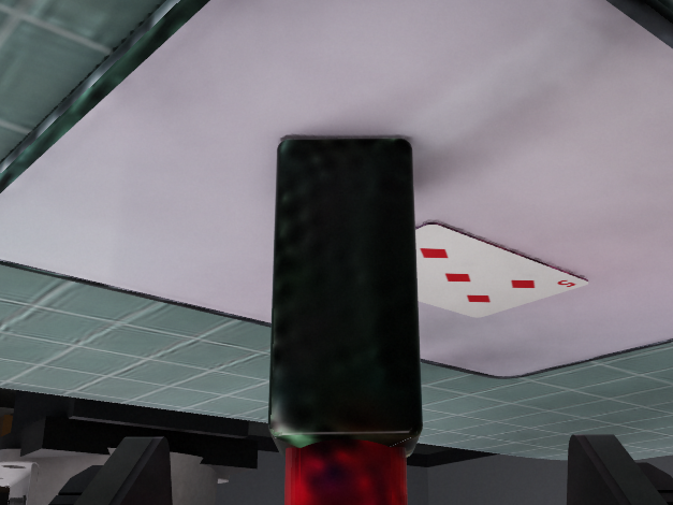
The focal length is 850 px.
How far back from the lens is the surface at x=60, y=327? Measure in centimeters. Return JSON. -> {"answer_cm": 39.1}
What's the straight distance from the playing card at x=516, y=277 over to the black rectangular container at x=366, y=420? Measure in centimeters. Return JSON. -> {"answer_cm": 13.8}
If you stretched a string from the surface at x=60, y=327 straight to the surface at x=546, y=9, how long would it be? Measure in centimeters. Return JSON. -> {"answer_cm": 28.8}
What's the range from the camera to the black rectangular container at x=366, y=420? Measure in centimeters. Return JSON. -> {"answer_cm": 19.2}
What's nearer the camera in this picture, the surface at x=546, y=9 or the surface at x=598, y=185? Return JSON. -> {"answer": "surface at x=546, y=9"}
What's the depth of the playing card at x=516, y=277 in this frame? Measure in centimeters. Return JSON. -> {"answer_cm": 31.3}
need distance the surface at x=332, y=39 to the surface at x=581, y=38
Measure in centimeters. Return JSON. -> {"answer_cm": 5.3}
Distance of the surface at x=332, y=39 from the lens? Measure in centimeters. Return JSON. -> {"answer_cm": 18.2}
